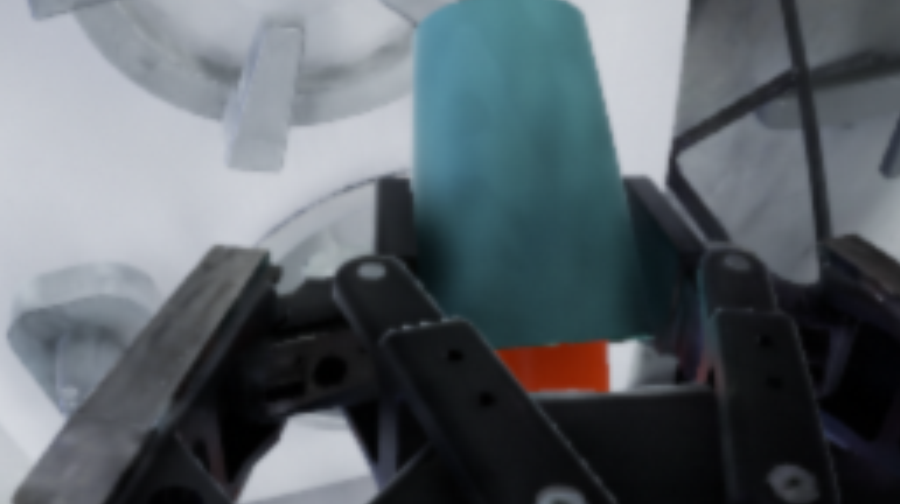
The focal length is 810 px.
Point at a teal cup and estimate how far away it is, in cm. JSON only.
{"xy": [495, 246], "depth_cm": 13.6}
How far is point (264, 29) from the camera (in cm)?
20.4
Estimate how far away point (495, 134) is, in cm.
14.2
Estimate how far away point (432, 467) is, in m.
0.087
